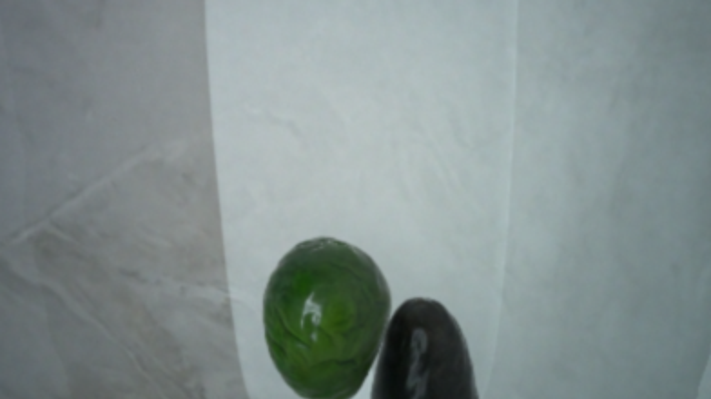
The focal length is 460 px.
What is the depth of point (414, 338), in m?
0.21
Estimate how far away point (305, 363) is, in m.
0.19
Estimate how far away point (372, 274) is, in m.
0.20
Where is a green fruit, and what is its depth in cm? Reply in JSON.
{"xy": [323, 334], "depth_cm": 18.8}
